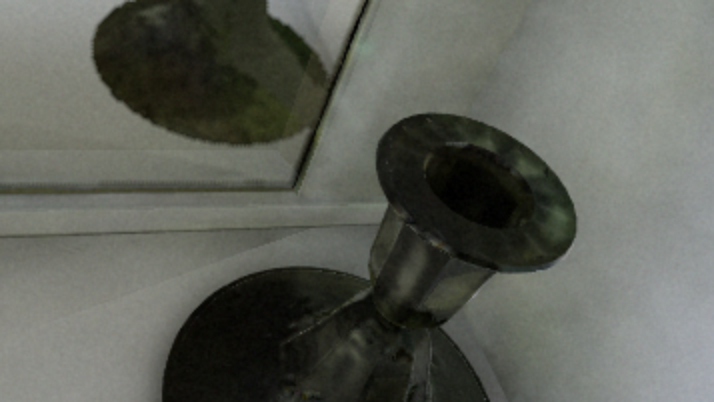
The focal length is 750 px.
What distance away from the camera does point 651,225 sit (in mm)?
180

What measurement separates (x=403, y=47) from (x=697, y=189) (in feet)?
0.27

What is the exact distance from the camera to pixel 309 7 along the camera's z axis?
0.635ft

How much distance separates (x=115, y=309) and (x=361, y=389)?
0.245 feet

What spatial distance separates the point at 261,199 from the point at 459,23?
80 millimetres

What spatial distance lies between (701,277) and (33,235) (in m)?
0.17

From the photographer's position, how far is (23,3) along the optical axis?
0.16m

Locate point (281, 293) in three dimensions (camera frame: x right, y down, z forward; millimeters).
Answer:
(-22, 26, 211)

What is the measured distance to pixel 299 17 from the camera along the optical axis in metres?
0.20

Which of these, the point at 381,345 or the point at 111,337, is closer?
the point at 381,345

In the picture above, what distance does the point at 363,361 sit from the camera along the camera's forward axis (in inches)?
6.62

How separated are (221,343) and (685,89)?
0.12 m

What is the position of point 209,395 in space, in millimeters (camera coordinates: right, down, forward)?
(-37, 48, 182)

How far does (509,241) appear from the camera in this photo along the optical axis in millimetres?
135

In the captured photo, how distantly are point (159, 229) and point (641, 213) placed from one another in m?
0.13

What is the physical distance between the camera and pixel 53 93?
185mm

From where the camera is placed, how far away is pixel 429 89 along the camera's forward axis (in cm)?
22.6

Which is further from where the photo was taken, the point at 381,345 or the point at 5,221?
the point at 5,221

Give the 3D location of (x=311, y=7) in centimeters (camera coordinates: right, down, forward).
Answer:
(-1.2, -5.0, 19.4)

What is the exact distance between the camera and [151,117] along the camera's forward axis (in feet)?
0.66
